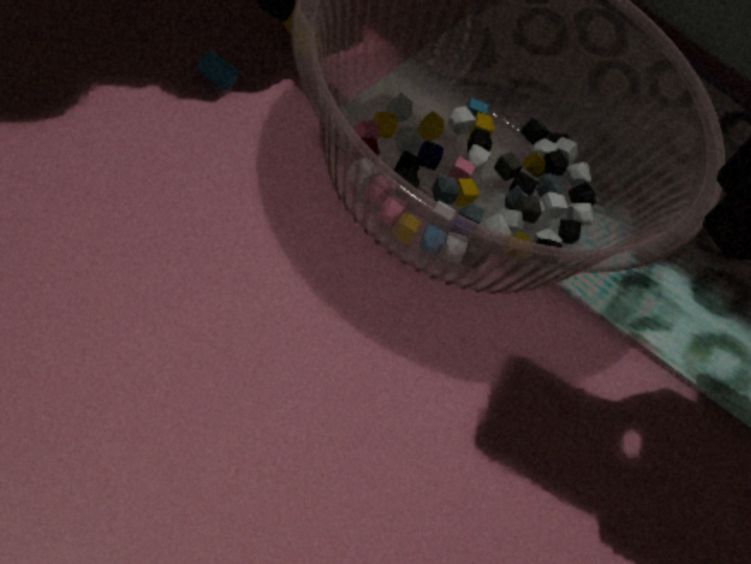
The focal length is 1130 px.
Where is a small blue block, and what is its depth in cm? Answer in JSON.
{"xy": [222, 76], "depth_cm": 43.7}
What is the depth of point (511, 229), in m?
0.431
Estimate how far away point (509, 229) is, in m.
0.431
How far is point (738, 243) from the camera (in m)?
0.316
